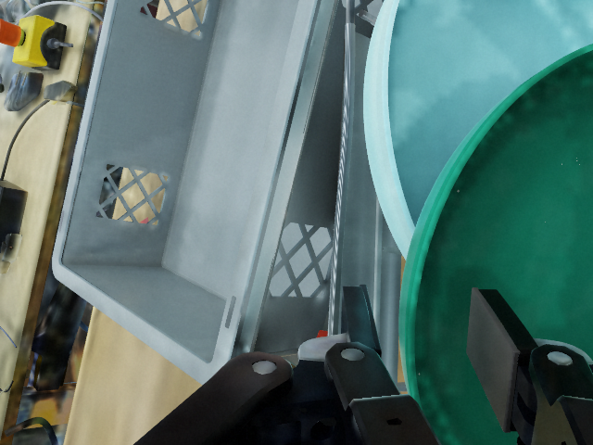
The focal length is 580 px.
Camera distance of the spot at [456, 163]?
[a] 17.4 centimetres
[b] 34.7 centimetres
a
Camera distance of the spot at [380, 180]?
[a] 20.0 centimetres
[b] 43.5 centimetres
a
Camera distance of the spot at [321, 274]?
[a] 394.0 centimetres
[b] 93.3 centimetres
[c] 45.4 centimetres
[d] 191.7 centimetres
c
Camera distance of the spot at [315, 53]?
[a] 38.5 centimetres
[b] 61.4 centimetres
a
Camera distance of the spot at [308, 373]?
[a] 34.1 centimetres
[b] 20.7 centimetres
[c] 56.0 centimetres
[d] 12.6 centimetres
d
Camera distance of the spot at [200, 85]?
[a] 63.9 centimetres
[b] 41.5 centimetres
a
